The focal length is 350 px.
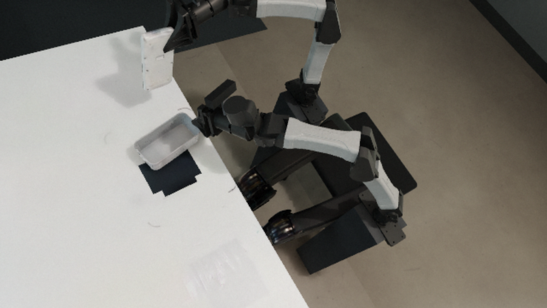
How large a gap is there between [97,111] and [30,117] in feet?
0.581

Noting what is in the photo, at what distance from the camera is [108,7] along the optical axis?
87.23 inches

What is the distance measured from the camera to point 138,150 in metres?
1.027

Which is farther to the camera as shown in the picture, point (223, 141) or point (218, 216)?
point (223, 141)

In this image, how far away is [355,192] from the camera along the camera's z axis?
1.369 metres

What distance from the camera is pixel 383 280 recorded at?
1.839 m

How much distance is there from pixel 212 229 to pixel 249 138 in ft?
0.983

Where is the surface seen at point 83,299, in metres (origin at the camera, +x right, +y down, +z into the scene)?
(-0.462, 0.354, 0.857)

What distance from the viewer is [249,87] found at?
219.5 centimetres

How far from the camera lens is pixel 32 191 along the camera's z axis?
37.00 inches

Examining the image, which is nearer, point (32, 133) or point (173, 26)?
point (173, 26)

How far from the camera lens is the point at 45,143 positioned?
1.003 m

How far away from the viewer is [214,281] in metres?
0.943

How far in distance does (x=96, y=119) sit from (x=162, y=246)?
0.444m

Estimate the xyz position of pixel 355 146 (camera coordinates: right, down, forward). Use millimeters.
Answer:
(196, -17, 837)

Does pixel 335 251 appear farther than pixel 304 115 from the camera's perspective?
Yes

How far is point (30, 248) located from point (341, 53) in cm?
217.8
